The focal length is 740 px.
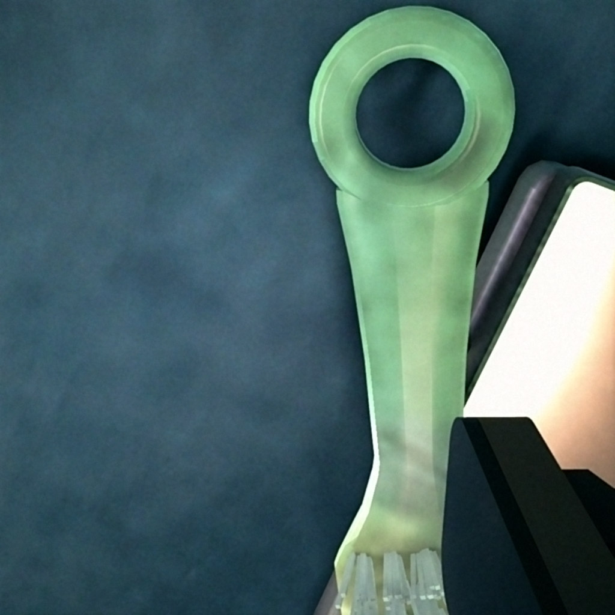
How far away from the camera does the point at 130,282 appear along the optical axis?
14.7cm

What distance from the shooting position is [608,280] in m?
0.13

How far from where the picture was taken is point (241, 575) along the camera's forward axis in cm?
17.4

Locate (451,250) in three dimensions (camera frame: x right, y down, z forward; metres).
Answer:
(0.024, -0.009, 0.121)

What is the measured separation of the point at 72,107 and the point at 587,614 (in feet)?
0.40

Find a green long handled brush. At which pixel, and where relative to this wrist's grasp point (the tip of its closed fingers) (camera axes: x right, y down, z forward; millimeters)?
(397, 522), offset (27, 20, 68)

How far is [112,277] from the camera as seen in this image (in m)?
0.15

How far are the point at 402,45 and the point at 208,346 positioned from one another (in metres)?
0.07

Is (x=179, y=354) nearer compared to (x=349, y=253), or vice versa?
(x=349, y=253)

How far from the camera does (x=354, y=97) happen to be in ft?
0.37

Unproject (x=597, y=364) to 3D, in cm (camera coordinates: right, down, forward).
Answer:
(5.3, 1.1, 13.6)

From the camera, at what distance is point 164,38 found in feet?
0.43

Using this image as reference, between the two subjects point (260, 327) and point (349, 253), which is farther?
point (260, 327)

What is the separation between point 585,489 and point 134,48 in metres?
0.11

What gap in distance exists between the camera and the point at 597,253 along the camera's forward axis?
0.13 m

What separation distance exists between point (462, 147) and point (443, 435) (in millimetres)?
52

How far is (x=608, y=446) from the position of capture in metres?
0.14
